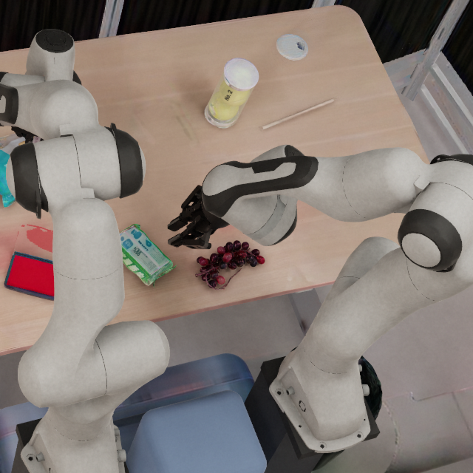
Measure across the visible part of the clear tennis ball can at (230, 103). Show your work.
Actual size: about 7.1 cm
Opposite edges: (212, 94), (242, 109)
Size in pixels = sqrt((242 - 212)^2 + (109 - 94)^2) = 34 px
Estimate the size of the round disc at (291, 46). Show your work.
Actual size: about 7.5 cm
Opposite edges: (277, 39), (306, 54)
Size in pixels = sqrt((306 - 277)^2 + (54 - 39)^2) = 33 px
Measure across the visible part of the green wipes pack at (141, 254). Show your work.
Actual size: about 7.3 cm
Opposite edges: (127, 268), (154, 243)
Size in pixels = sqrt((154 - 127)^2 + (268 - 243)^2) = 37 px
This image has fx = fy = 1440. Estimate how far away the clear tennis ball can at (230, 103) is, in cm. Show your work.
Depth = focal length * actual size / size in pixels = 1440 * 7.1 / 34 = 300.7 cm
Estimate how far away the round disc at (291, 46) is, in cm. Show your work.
Depth = focal length * actual size / size in pixels = 1440 * 7.5 / 33 = 327.3 cm
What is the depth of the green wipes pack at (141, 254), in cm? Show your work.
Depth = focal length * actual size / size in pixels = 1440 * 7.3 / 37 = 284.1 cm
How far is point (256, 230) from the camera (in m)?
2.51
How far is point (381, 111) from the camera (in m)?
3.24
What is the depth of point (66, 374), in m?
2.29
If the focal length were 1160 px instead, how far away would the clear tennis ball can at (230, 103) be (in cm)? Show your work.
Depth = focal length * actual size / size in pixels = 1160 * 7.1 / 34 = 242.2 cm
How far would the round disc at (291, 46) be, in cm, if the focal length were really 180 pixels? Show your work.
Depth = focal length * actual size / size in pixels = 180 * 7.5 / 33 = 40.9 cm
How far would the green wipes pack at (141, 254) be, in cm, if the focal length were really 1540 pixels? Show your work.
Depth = focal length * actual size / size in pixels = 1540 * 7.3 / 37 = 303.8 cm
